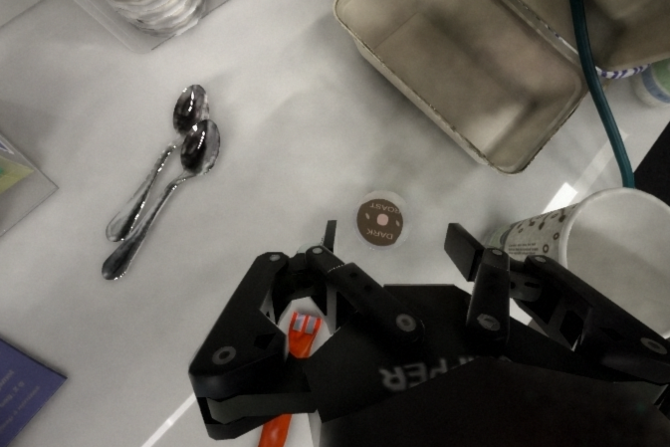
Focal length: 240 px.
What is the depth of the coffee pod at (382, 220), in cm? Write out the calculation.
Actual size: about 5.1 cm
Edges: (382, 190), (382, 250)
Size in the image = 250 - 190 = 60 px
Depth = focal length * actual size / size in the image = 240 * 5.1 / 60 = 20.4 cm
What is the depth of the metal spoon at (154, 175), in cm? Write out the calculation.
Actual size: about 16.3 cm
Edges: (118, 241), (203, 89)
Size in the image = sqrt((203 - 118)^2 + (241 - 89)^2) = 174 px
Depth = focal length * actual size / size in the image = 240 * 16.3 / 174 = 22.5 cm
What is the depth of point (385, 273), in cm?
23.8
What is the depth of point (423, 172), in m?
0.26
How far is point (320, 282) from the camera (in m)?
0.11
